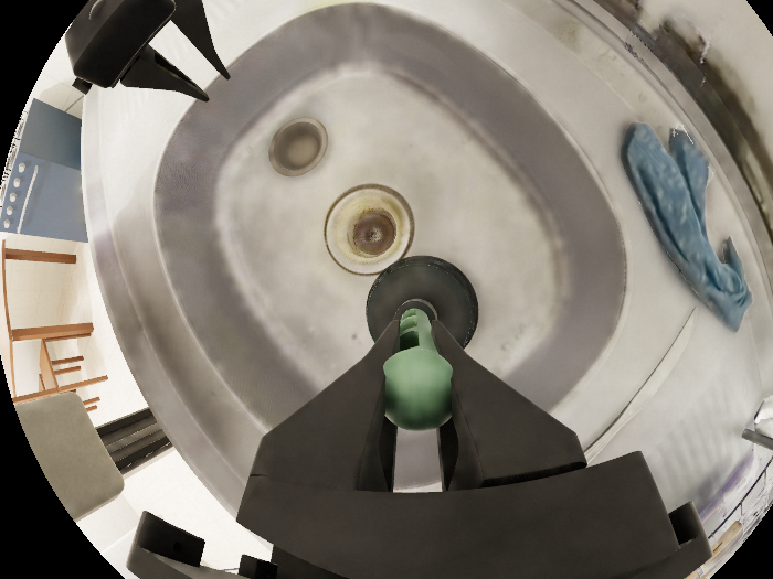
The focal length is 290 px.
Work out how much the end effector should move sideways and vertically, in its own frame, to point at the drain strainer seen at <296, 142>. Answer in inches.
left 5.1 in, then up 2.4 in
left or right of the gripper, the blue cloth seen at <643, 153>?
right
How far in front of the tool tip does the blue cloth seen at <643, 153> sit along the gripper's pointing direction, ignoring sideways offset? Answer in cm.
8.4 cm
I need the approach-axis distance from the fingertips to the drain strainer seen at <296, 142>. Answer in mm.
233 mm
